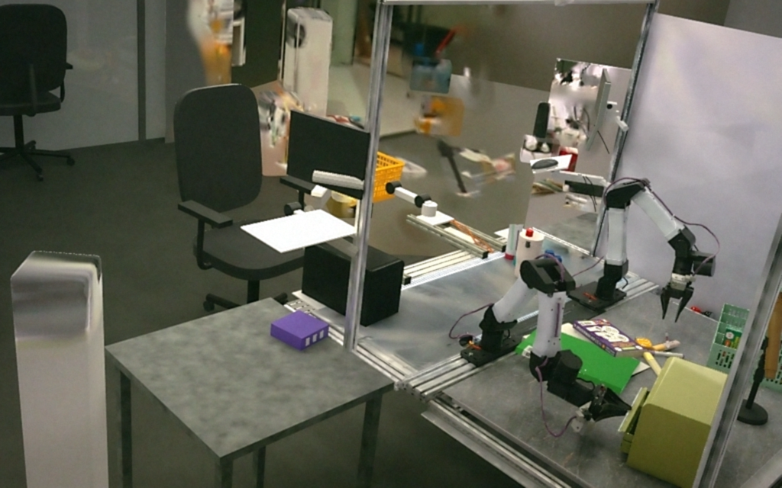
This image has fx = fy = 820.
Euclidean the purple book at (617, 340)–the purple box at (289, 331): 1.00 m
the purple box at (289, 331) width, estimated: 0.14 m
camera-to-purple box at (289, 331) distance: 2.31 m
camera range to the purple book at (617, 340): 2.50 m
